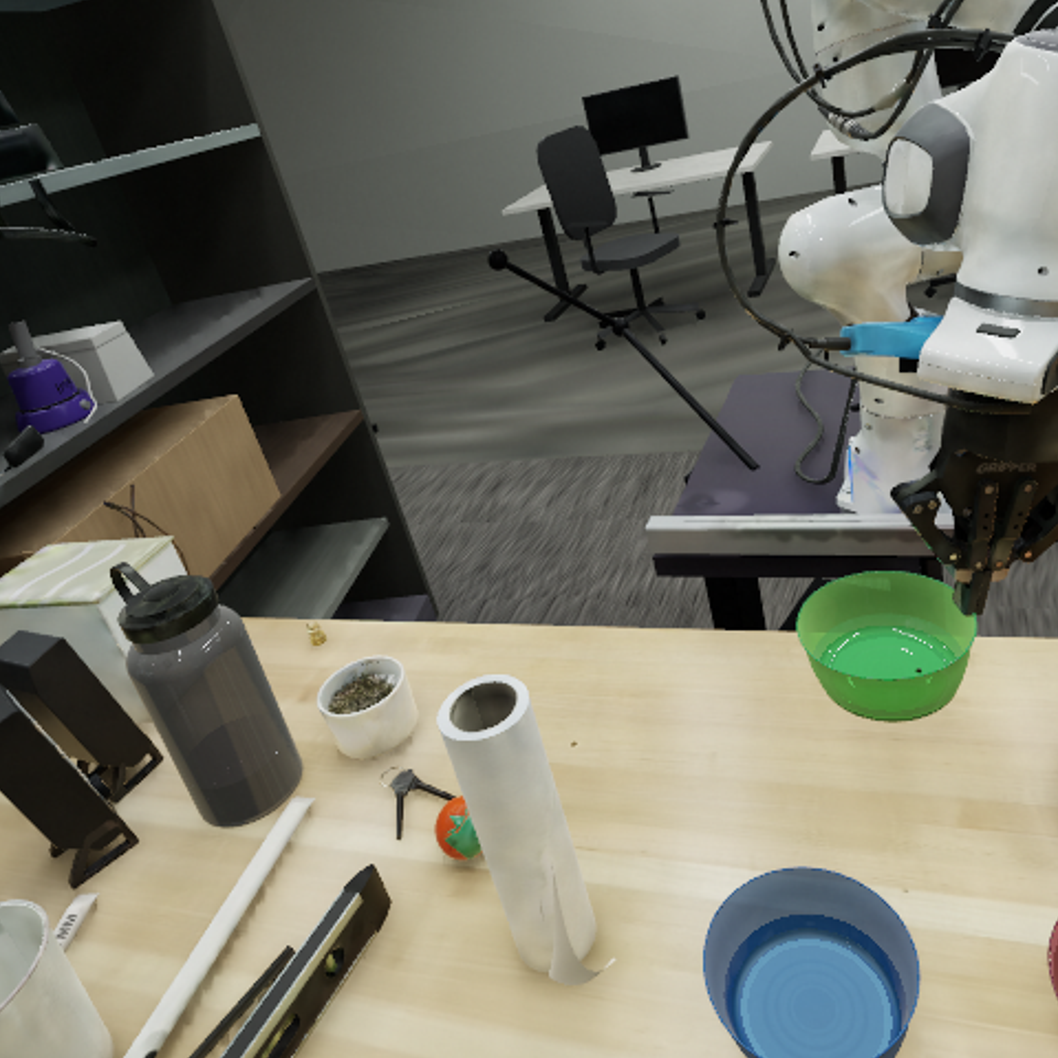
For my lab report, what is the width of the green bowl @ x=869, y=629? 11.4 centimeters
Which one's nearer, the green bowl @ x=869, y=629 or the blue bowl @ x=823, y=990? The blue bowl
Roughly how far is the long dark block @ x=344, y=931 from the blue bowl @ x=823, y=990 in the actual scene? 31.3 centimeters
